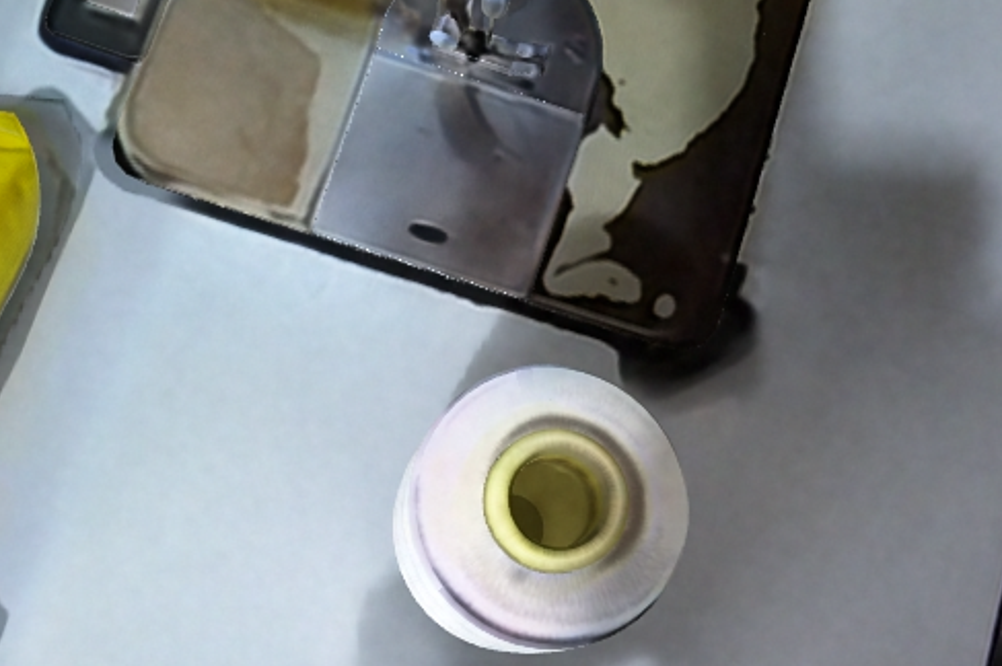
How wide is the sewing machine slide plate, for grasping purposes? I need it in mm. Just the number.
63
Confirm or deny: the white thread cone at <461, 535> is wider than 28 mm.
yes
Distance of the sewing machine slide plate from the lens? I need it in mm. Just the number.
297
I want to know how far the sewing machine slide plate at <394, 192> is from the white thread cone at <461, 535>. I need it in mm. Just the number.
146
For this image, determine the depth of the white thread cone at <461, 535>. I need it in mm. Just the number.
178
